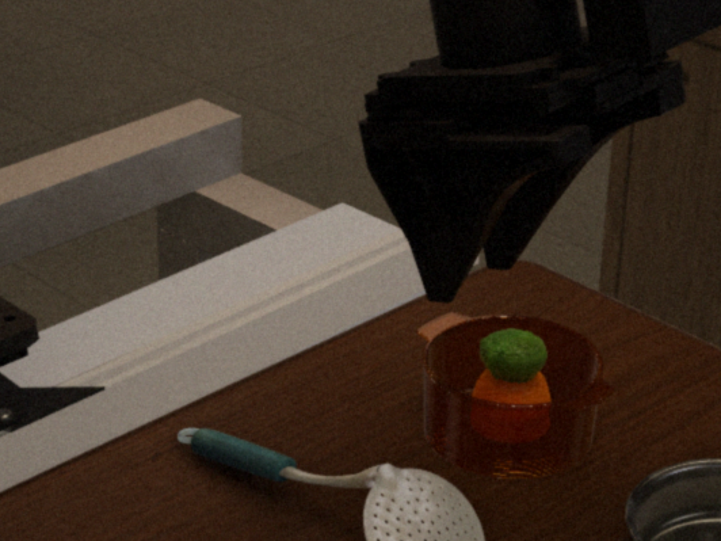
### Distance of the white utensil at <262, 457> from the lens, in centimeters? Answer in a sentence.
It's roughly 84.9 cm from the lens.

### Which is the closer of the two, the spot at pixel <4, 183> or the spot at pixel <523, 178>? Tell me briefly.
Looks like the spot at pixel <523, 178>.

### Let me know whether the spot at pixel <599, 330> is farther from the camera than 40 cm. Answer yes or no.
yes

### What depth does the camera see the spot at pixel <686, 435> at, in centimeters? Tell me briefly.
Roughly 90.5 cm.

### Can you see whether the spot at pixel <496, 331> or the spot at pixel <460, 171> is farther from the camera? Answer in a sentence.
The spot at pixel <496, 331>, it's more distant.

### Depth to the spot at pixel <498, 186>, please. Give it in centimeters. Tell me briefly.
Approximately 73.3 cm.

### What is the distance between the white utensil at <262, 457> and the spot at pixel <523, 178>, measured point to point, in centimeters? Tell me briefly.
approx 19.9 cm

